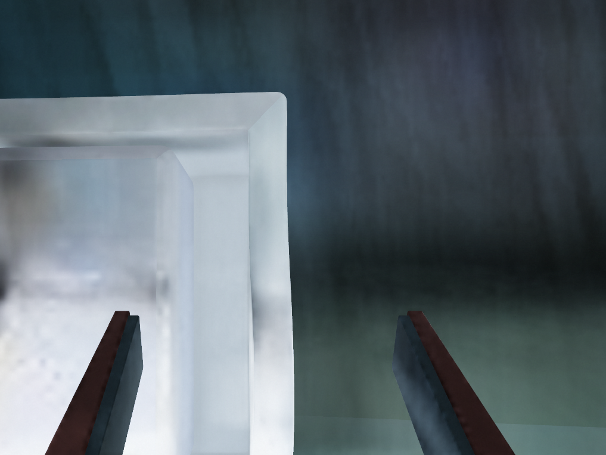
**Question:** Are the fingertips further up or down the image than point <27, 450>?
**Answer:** up

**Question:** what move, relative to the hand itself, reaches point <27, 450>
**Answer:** left by 91 mm, down by 68 mm, forward by 11 mm

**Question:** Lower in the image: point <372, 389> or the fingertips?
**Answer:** point <372, 389>

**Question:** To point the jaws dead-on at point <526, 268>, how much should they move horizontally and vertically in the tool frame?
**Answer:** right by 150 mm, down by 51 mm

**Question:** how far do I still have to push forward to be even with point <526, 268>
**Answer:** 125 mm

